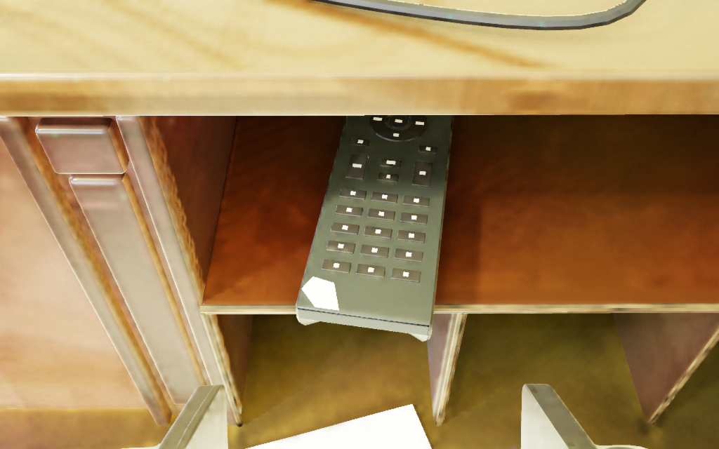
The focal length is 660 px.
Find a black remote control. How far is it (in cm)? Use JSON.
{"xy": [366, 196], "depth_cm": 27.9}
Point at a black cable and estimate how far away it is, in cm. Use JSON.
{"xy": [616, 10], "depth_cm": 18.0}
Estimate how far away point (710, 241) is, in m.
0.295
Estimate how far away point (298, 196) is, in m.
0.314
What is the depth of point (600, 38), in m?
0.196
